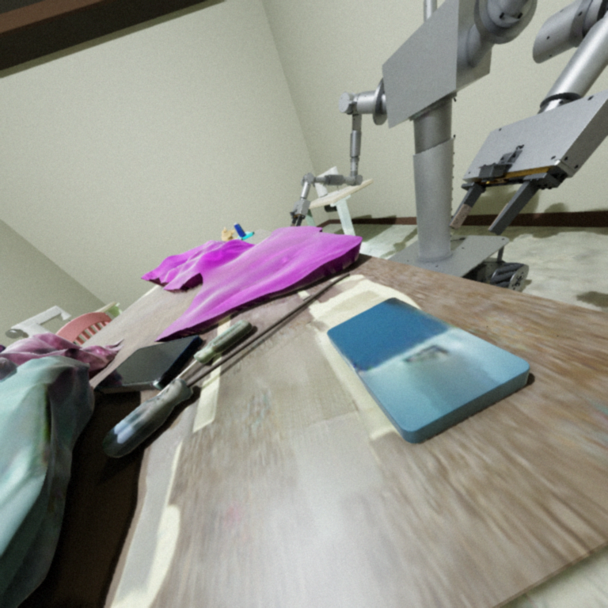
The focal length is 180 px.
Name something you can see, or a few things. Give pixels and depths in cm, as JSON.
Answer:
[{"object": "green handled screwdriver", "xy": [245, 327], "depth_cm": 23.6}, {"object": "blue flat box", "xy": [412, 384], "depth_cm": 10.4}, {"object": "black smartphone", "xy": [150, 362], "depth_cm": 26.5}, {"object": "magenta fabric", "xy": [269, 275], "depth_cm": 36.9}]

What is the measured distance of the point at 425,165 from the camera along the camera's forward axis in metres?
0.83

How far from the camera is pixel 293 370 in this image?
16.7cm

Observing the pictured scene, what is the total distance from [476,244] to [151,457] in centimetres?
151.0

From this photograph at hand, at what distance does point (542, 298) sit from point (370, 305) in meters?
0.12

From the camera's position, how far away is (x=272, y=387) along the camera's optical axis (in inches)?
6.30

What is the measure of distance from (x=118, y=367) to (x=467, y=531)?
439 mm

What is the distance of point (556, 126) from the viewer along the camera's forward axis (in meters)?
0.26

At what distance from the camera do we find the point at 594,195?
3.647ft

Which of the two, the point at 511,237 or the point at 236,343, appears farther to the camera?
the point at 511,237

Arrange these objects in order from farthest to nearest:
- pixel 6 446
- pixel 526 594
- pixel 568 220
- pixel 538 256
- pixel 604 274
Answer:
pixel 568 220, pixel 538 256, pixel 604 274, pixel 526 594, pixel 6 446

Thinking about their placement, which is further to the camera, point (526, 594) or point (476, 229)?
point (476, 229)

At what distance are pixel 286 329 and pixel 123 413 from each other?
8.74 inches

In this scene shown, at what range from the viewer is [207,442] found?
14.3cm

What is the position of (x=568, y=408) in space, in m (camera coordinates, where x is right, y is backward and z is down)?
(0.125, -0.084, 0.049)

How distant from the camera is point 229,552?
0.296 ft

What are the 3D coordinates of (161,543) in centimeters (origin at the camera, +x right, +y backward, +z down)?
(-8.3, -10.4, 14.0)

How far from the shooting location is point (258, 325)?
0.26 metres
